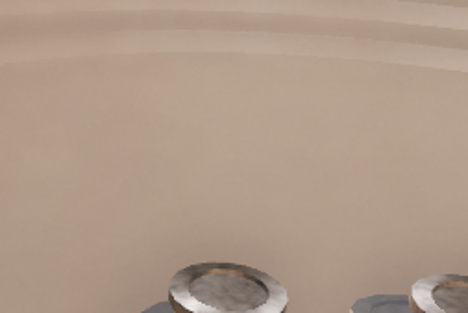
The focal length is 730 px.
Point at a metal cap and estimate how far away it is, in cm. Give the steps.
Position in the image: (252, 299)
Edge pixels: (172, 308), (286, 308)
Span in pixels = 286 - 172 = 114 px
Actual span ≈ 2.2 cm
Depth = focal length * actual span / span in pixels = 730 * 2.2 / 114 = 14.1 cm
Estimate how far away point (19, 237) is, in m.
0.143
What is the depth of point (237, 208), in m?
0.165
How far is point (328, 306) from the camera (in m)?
0.177
